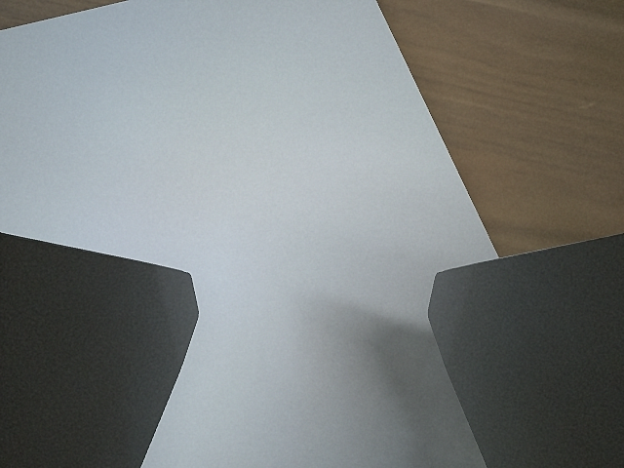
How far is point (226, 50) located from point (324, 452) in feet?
0.545

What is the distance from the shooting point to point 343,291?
143 mm

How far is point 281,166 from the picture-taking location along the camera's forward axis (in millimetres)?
159

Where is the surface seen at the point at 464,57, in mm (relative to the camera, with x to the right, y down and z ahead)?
(69, -80, 179)

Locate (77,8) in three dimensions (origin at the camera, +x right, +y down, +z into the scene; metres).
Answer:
(-0.112, -0.108, 0.190)

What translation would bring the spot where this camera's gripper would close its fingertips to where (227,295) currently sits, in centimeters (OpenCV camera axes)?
(-3.1, 1.0, 6.1)

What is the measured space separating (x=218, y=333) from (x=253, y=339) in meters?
0.012

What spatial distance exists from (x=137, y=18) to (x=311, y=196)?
0.397 feet

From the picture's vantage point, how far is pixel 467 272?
6.3 cm

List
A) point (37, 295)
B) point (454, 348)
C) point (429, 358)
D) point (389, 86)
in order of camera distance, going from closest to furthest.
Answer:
point (37, 295) → point (454, 348) → point (429, 358) → point (389, 86)

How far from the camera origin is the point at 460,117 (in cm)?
16.9

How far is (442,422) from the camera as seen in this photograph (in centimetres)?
13.0

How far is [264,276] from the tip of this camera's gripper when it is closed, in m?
0.066

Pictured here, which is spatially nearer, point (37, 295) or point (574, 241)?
point (37, 295)

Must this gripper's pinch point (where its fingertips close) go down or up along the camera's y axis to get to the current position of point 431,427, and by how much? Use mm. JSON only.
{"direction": "down", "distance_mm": 51}

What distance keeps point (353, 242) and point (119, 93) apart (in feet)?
0.392

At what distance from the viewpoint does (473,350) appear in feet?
0.202

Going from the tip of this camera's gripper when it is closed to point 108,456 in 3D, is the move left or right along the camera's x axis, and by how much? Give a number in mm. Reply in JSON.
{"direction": "left", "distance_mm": 26}

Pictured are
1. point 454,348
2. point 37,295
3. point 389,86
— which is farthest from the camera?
point 389,86

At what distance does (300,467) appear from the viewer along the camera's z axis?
0.413 ft

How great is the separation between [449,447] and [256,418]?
63 mm

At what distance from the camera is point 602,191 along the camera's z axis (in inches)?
6.22

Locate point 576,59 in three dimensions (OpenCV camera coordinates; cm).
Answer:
(11.9, -7.8, 17.8)

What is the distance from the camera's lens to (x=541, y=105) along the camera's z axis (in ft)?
0.560

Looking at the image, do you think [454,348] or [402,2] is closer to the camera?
[454,348]

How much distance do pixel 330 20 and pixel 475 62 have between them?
0.069 metres

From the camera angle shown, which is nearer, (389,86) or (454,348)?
(454,348)
